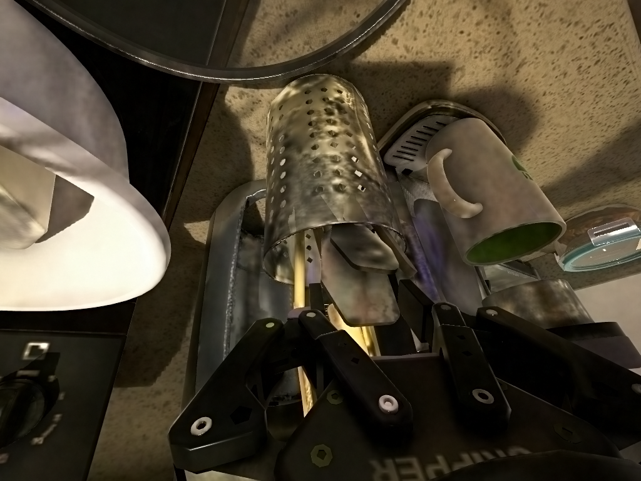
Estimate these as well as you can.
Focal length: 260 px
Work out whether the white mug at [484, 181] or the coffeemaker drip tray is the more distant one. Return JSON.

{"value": "coffeemaker drip tray"}

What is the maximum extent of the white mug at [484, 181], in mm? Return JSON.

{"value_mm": 164}

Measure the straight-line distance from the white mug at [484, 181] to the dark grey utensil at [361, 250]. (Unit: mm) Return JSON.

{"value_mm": 175}

